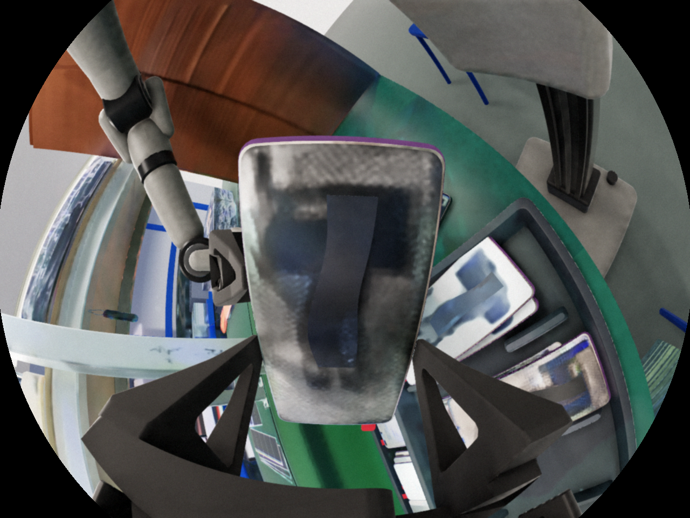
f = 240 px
### Quick one: the surface at (221, 240) nearer the lens than the phone screen panel at (347, 264)?
No

### Quick one: the surface at (423, 134) nearer the lens than the surface at (344, 101)?
Yes

### Quick one: the surface at (415, 164) nearer the lens than the surface at (239, 499)?
No

### Quick one: the surface at (310, 188) nearer the lens than the surface at (492, 41)?
Yes

### Estimate, in the real 3D scene, the distance from the phone screen panel at (347, 264) to the surface at (310, 188). Tell me briefly.
It comes to 0.031 m.

